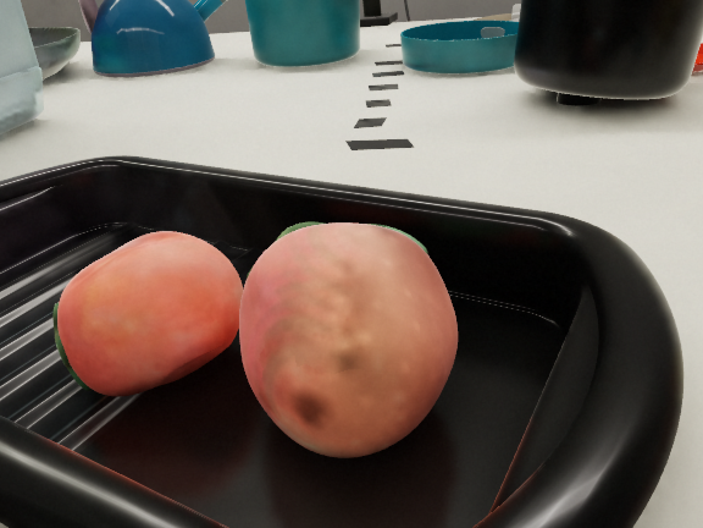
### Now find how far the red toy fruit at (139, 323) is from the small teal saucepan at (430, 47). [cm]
~42.7 cm

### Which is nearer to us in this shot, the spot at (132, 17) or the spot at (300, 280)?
the spot at (300, 280)

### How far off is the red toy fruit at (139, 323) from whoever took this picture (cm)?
~14.8 cm

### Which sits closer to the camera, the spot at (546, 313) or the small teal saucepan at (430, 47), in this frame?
the spot at (546, 313)

